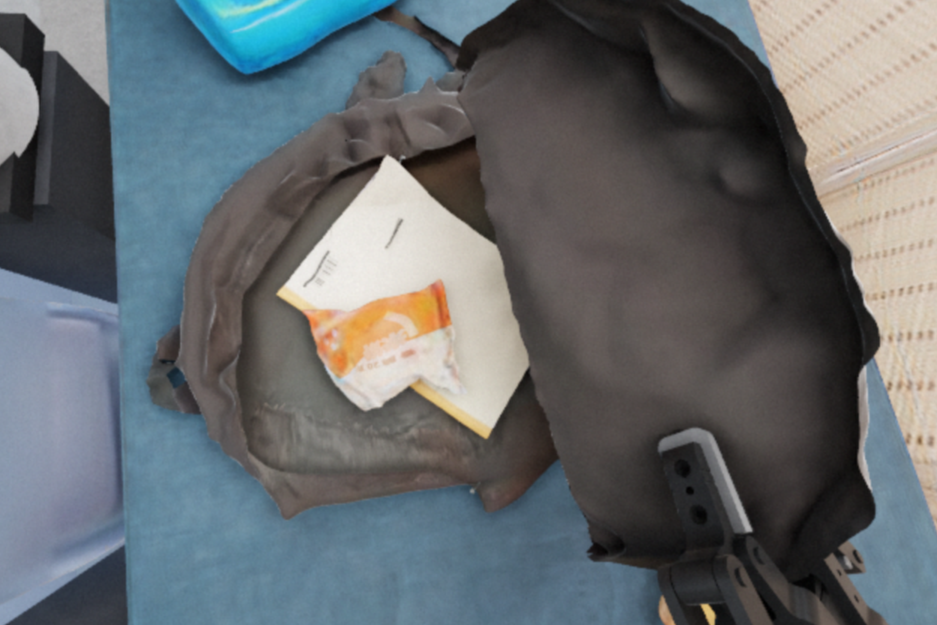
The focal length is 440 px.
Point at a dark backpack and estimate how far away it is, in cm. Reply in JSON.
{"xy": [544, 105], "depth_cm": 22.9}
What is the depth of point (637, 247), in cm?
20.3
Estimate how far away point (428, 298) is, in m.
0.356
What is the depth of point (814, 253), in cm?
16.0
